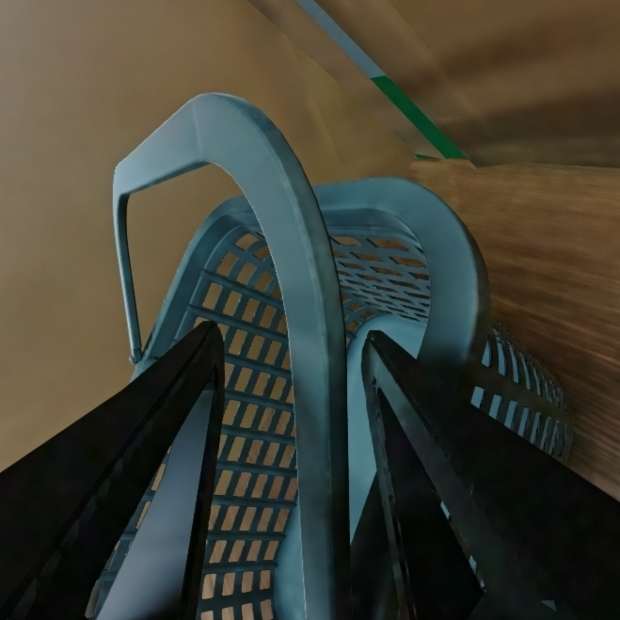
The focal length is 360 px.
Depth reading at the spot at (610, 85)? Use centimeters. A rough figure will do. 25
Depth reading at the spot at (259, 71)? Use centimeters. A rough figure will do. 37
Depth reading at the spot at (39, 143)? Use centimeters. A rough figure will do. 31
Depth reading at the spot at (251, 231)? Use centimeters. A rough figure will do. 32
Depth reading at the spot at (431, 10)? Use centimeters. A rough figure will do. 25
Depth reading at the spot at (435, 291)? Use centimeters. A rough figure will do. 13
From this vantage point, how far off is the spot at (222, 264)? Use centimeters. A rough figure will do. 46
